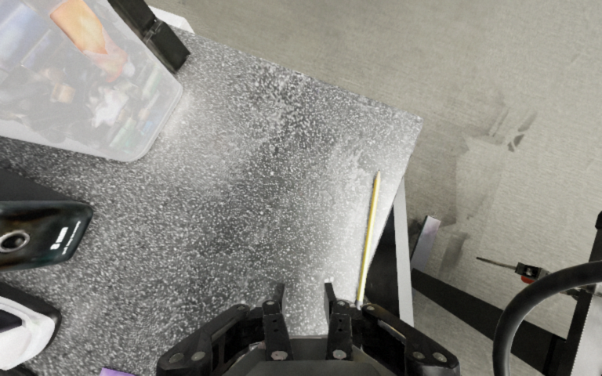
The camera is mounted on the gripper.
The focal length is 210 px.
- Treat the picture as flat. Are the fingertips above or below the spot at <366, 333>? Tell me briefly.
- The fingertips appear above the spot at <366, 333> in the picture.
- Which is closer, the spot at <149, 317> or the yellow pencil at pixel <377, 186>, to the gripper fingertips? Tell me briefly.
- It would be the yellow pencil at pixel <377, 186>.
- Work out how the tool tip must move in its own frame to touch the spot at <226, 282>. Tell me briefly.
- It's 0.100 m left, 0.020 m down and 0.086 m forward.
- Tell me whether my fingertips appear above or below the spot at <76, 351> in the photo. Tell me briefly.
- The fingertips appear above the spot at <76, 351> in the photo.
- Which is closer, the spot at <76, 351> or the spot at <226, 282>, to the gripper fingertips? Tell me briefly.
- It would be the spot at <226, 282>.
